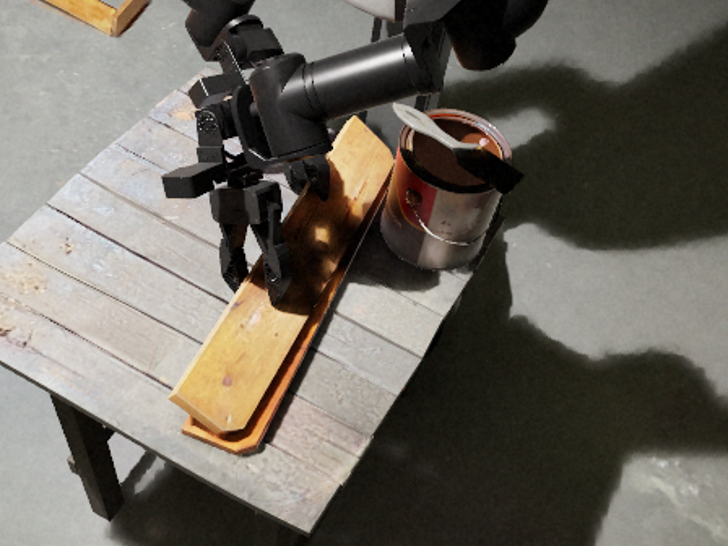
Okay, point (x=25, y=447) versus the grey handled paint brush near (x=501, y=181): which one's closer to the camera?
The grey handled paint brush near (x=501, y=181).

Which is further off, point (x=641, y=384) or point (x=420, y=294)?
Point (x=641, y=384).

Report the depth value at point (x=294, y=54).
1.05 m.

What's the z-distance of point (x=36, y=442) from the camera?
1.96 m.

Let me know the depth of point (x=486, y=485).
2.02 m.

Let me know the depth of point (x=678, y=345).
2.32 m.

